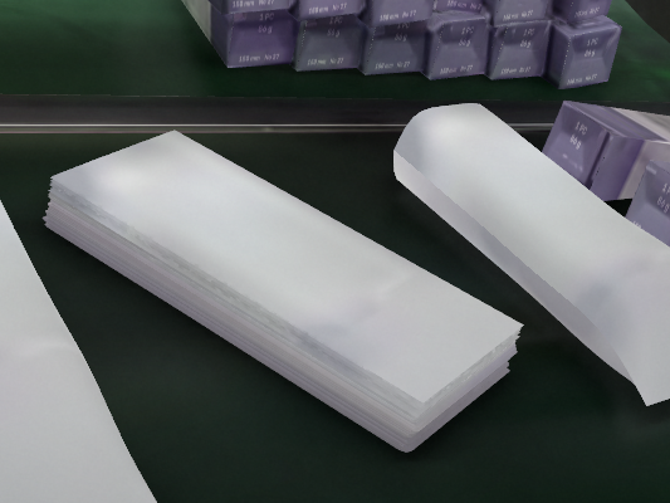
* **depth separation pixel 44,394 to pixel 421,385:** 2.9 in
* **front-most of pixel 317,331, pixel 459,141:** Pixel 317,331
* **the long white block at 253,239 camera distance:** 24.6 in
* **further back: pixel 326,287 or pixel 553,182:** Pixel 553,182
